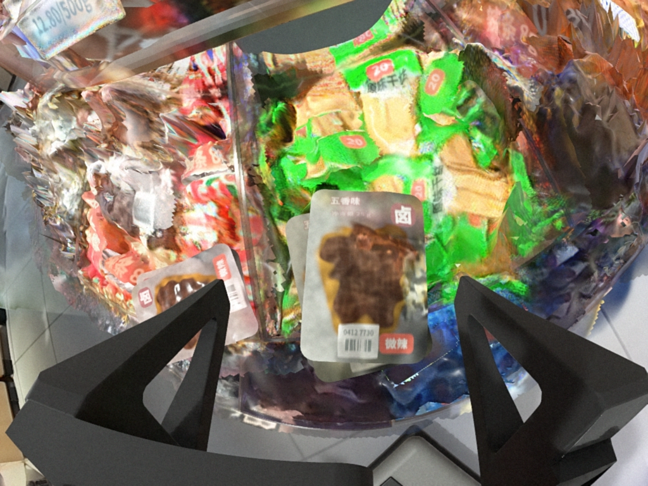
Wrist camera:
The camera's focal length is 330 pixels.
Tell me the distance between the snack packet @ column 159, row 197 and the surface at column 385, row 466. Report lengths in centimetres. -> Measured in 3D, the distance from the snack packet @ column 159, row 197 to the surface at column 385, row 466 is 93.0 centimetres.
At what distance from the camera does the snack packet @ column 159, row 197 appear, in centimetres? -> The depth of the snack packet @ column 159, row 197 is 25.4 centimetres.
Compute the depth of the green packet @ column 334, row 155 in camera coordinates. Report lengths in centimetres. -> The depth of the green packet @ column 334, row 155 is 23.9 centimetres.
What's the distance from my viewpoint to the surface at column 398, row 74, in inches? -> The surface at column 398, row 74 has a depth from the camera of 9.7 inches.
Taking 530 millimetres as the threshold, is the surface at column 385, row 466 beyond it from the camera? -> Yes
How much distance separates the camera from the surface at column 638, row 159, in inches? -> The surface at column 638, row 159 lies at roughly 5.4 inches from the camera.
